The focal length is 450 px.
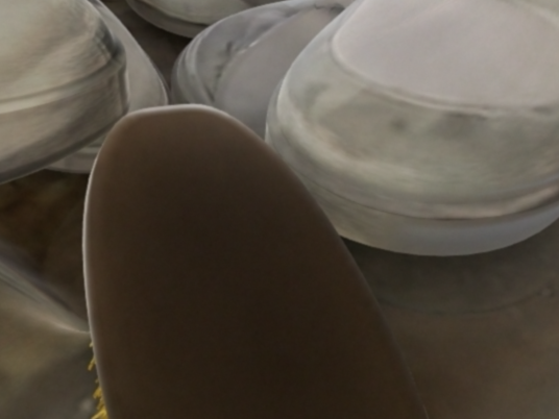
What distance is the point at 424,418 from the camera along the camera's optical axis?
66 mm

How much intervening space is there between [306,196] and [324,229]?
0.010 metres

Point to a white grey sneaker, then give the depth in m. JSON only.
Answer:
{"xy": [525, 6], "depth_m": 0.130}

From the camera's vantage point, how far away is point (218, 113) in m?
0.115

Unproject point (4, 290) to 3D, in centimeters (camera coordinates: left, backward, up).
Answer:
(8.4, -12.9, -2.5)

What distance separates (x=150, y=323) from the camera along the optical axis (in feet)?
0.225

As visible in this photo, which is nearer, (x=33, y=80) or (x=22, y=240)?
(x=33, y=80)

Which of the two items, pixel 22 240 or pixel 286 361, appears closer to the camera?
pixel 286 361

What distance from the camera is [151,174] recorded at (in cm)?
9.4

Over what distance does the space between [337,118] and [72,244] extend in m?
0.163

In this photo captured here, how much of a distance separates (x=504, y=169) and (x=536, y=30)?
41 mm

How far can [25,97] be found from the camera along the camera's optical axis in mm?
117

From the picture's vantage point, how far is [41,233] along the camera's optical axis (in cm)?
21.9

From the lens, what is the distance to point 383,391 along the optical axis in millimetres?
67

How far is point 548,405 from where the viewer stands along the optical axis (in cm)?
10.7

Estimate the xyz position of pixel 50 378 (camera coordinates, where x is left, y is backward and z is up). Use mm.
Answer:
(55, -99, -41)

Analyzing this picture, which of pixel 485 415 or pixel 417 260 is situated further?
pixel 417 260

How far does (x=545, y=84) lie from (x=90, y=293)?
0.112 m
